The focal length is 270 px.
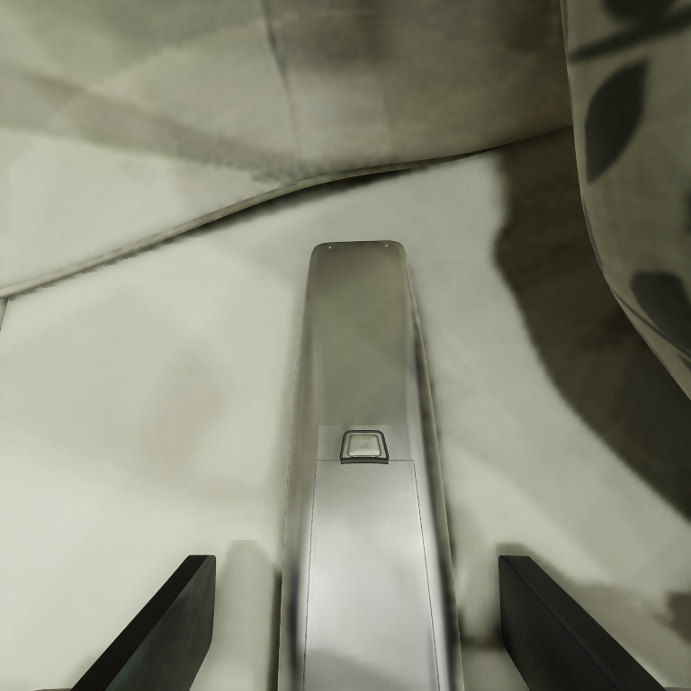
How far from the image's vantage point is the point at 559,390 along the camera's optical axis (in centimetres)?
9.8

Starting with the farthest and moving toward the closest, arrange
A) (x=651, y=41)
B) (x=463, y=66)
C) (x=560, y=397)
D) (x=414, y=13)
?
(x=463, y=66) → (x=414, y=13) → (x=560, y=397) → (x=651, y=41)

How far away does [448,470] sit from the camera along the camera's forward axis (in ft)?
0.284

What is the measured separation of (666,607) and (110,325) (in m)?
0.213

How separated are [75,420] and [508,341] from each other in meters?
0.172

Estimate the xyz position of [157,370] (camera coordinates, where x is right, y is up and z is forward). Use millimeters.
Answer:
(-77, -10, 110)

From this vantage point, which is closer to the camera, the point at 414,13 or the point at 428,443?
the point at 428,443

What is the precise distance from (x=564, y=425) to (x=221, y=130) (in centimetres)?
18.6

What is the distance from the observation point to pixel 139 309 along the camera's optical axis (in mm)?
128

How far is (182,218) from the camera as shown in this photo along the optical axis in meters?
0.147

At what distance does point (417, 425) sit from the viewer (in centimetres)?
7.5

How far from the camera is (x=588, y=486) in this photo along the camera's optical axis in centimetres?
8.2

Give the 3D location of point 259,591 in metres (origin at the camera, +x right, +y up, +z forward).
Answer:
(-0.023, -0.067, 0.072)

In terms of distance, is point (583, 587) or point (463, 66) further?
point (463, 66)

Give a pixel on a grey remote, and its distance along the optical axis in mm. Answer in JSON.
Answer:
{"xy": [347, 471], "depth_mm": 68}

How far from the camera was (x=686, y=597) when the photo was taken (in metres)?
0.069

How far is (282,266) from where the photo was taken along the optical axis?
0.459 ft

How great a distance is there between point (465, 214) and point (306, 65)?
108mm
